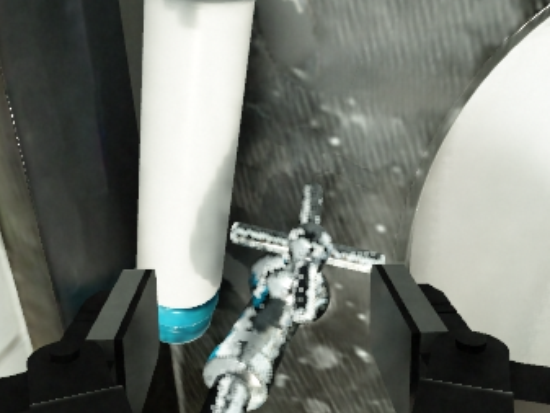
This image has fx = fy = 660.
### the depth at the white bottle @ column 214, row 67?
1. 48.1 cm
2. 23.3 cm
2

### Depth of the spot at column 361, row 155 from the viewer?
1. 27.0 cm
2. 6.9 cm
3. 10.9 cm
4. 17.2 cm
1

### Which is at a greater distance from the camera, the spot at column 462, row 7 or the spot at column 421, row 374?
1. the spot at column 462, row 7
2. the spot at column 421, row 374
1

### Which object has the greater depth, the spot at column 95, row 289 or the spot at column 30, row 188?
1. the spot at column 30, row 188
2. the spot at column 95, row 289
2

